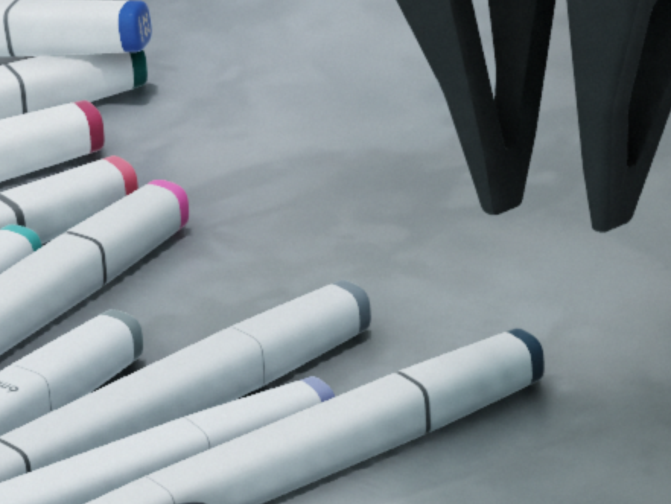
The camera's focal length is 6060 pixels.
Estimate depth: the spot at pixel x=559, y=378.
1: 1ft
2: 5ft
3: 3ft

2

I need to know: is the spot at pixel x=318, y=81 over 3ft from the camera?
1: Yes
2: No

1

Which has the larger distance to the camera, the spot at pixel x=92, y=75 or the spot at pixel x=516, y=151?
1: the spot at pixel x=516, y=151
2: the spot at pixel x=92, y=75

2

What's the depth of the spot at pixel x=238, y=229 in this frame?
1: 22ft
2: 11ft
3: 5ft
4: 45ft

3

Estimate the camera's range to the spot at pixel x=483, y=360. No need to be exact.

5ft.

